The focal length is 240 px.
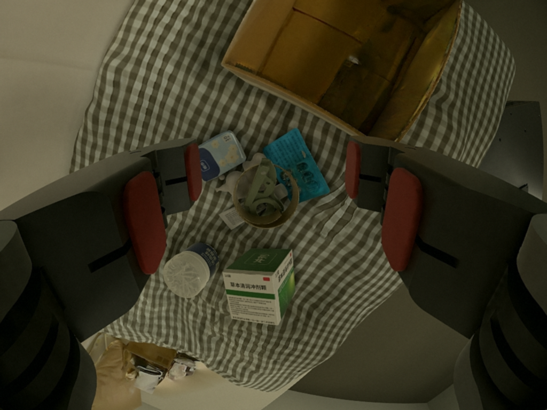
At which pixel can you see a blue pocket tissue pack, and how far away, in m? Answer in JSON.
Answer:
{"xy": [218, 151], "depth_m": 0.311}

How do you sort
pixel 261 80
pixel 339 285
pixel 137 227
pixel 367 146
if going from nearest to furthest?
pixel 137 227, pixel 367 146, pixel 261 80, pixel 339 285

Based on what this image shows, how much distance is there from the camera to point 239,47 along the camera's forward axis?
195 millimetres

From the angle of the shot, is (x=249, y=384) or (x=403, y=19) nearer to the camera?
(x=403, y=19)

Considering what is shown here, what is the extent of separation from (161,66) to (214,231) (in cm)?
26.0

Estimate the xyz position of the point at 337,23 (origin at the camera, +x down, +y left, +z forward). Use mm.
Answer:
(-233, -82, 240)

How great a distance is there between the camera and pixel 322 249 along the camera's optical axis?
1.120ft

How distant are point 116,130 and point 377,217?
388 mm

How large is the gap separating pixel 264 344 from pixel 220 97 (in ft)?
1.358

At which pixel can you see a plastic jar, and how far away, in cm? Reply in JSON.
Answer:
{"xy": [180, 275], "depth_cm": 30.7}

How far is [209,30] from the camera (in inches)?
9.57

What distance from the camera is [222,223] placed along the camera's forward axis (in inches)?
15.01

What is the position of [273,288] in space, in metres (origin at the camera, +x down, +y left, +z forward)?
(0.096, 0.000, 0.264)

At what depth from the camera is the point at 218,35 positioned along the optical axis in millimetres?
251

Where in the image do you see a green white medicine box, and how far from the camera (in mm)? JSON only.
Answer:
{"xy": [251, 284], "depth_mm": 273}

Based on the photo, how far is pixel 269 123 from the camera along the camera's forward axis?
0.308 meters

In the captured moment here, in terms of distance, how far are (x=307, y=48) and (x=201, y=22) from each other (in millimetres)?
143

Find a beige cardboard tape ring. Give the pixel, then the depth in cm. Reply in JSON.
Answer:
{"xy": [259, 223], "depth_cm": 30.2}

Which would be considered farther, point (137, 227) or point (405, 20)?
point (405, 20)

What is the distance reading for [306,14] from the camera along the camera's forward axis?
9.39 inches

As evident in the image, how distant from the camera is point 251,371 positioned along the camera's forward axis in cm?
41.7
